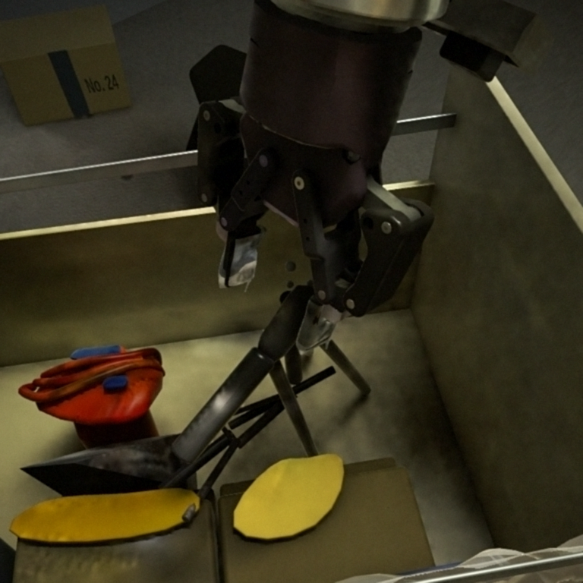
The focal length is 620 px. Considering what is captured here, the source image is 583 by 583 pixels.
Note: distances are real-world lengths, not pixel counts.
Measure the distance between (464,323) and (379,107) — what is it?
0.279m

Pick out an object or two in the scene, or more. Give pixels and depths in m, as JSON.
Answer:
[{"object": "black tripod", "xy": [187, 444], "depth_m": 0.361}]

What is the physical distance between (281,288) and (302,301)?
0.238 metres

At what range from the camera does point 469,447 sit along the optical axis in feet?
1.740

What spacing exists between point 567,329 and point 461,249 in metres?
0.153

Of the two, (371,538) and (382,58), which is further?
(371,538)

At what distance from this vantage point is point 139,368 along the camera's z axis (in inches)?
17.85

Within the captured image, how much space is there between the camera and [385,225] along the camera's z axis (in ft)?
0.893

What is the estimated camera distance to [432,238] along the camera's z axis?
55.2cm

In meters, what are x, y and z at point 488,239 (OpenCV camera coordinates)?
(0.136, -0.036, 0.432)

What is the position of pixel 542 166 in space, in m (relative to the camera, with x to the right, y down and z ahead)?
(0.140, -0.070, 0.349)

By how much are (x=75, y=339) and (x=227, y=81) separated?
3.644ft

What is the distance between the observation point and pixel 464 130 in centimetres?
44.8

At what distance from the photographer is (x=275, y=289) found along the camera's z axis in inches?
23.54

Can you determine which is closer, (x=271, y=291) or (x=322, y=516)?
(x=322, y=516)

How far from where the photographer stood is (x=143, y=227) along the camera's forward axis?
1.672ft

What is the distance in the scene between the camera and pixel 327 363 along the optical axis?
2.023 feet

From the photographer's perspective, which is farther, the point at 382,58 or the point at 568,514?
the point at 568,514
